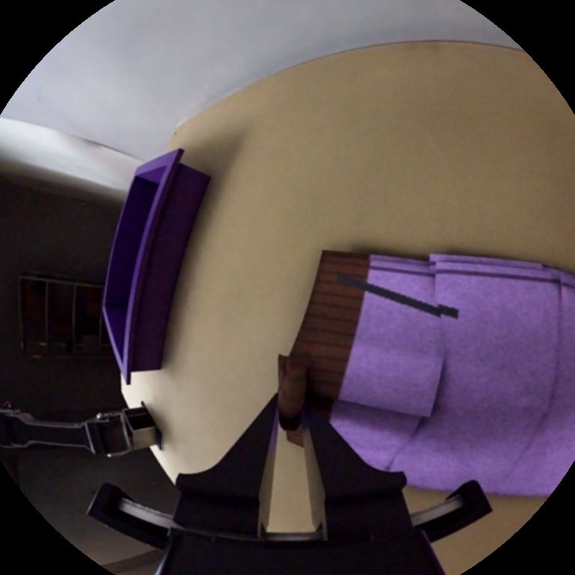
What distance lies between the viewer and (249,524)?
46 millimetres

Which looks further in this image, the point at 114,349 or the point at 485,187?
the point at 114,349

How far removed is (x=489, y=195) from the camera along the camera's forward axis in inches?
3.97

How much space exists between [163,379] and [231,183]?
1.052ft

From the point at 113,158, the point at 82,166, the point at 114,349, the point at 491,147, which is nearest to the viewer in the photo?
the point at 491,147

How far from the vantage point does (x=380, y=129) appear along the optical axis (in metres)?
0.149

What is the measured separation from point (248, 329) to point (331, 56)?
1.142 feet

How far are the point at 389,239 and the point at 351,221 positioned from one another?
33 mm

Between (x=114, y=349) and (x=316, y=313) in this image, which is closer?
(x=316, y=313)

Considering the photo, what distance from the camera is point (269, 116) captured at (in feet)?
0.770

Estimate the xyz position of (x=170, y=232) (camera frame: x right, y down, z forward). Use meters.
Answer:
(-0.158, -0.074, 0.277)

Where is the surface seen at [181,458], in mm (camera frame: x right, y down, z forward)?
(-182, 292, 290)

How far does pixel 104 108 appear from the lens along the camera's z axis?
0.335m

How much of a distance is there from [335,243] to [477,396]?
0.460 ft

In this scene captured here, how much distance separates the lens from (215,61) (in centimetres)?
23.8

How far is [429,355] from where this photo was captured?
10.0 centimetres

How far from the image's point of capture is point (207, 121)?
0.343 metres
